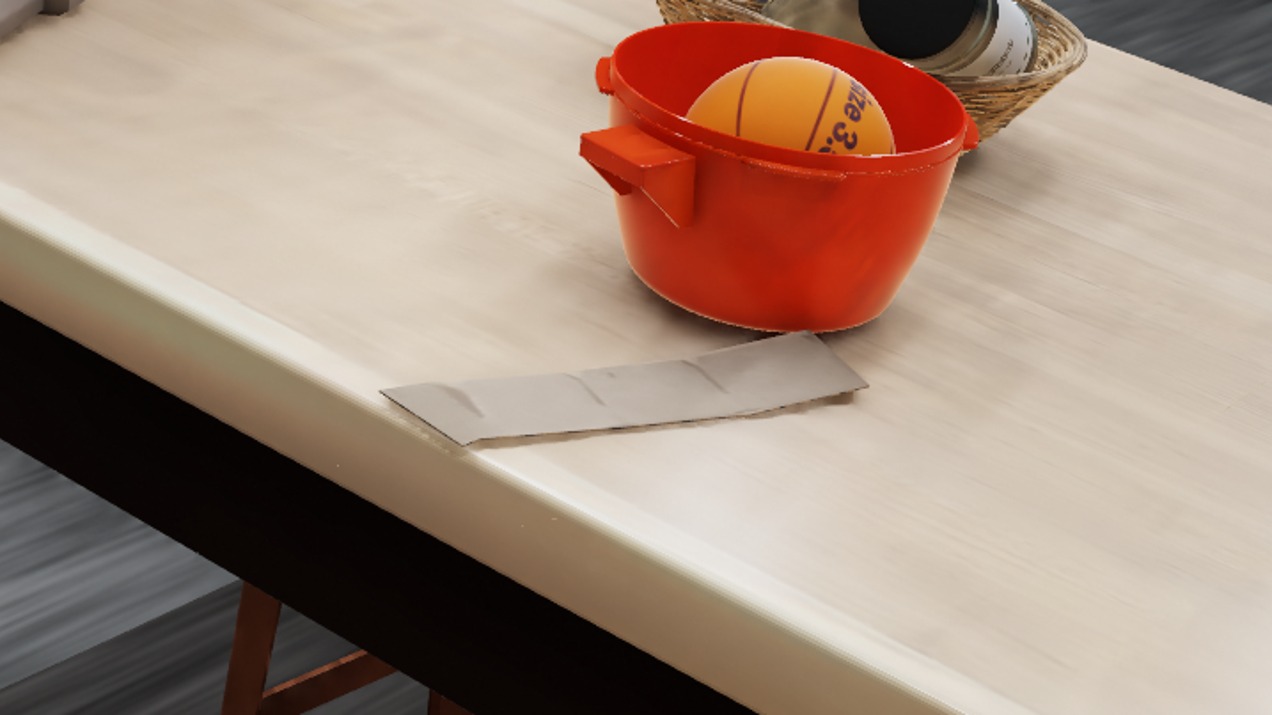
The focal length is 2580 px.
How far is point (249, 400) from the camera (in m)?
0.926
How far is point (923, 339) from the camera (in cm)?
99.0
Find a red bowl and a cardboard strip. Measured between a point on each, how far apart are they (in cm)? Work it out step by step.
Red bowl: at (774, 258), depth ≈ 93.8 cm
Cardboard strip: at (793, 355), depth ≈ 94.8 cm
Gap across the image ≈ 3.5 cm
Depth gap = 94.8 - 93.8 = 1.0 cm
Total distance = √(gap across the image² + depth gap²) = √(3.5² + 1.0²) = 3.6 cm
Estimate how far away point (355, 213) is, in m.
1.017
